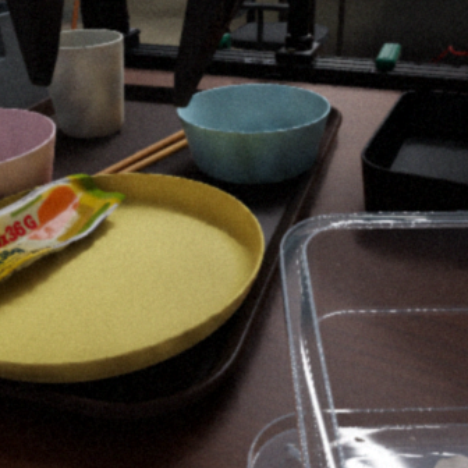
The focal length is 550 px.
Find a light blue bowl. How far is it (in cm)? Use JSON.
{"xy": [256, 124], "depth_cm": 49.3}
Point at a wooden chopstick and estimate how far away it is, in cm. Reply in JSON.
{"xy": [163, 156], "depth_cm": 46.0}
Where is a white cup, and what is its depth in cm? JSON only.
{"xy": [99, 87], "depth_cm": 47.8}
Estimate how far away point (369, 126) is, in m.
0.543
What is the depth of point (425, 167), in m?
0.452
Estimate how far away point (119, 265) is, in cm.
32.5
